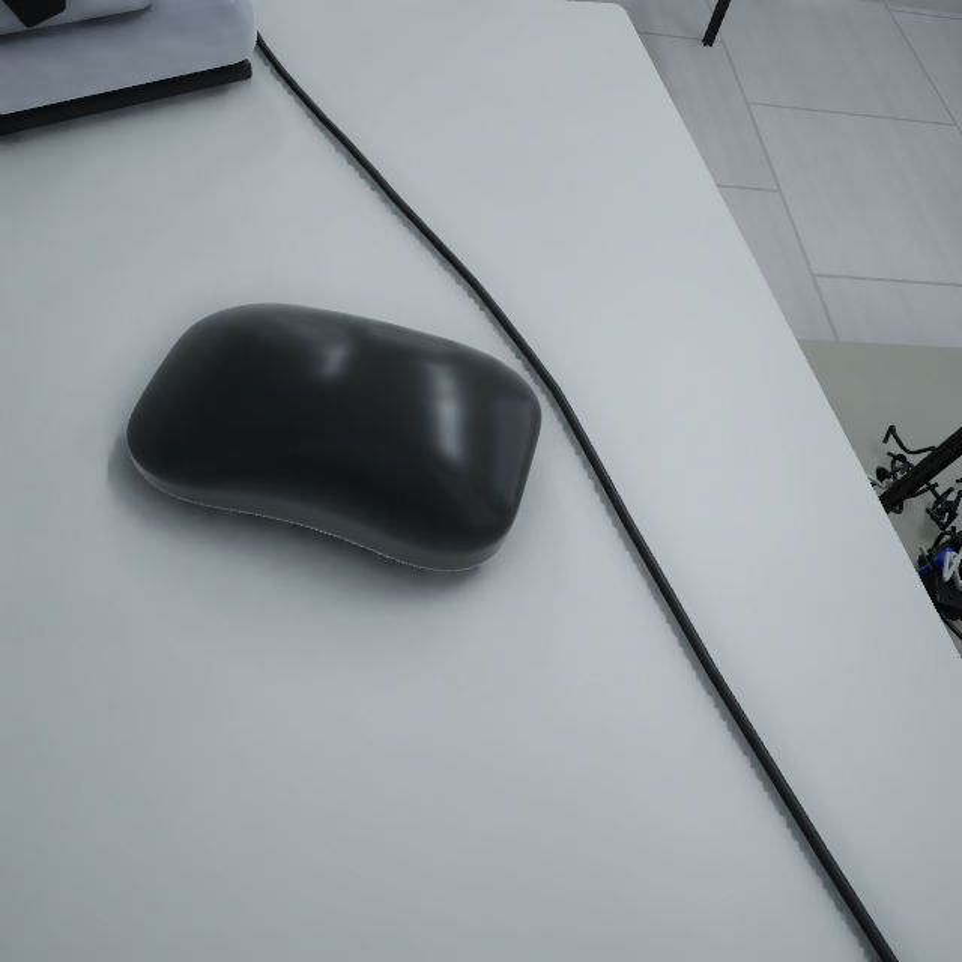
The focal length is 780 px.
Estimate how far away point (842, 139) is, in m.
1.633
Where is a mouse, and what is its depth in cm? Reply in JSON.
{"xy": [384, 477], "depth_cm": 18.2}
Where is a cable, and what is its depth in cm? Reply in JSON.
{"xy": [332, 128], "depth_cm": 28.6}
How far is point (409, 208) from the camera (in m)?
0.270
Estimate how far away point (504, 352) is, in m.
0.248
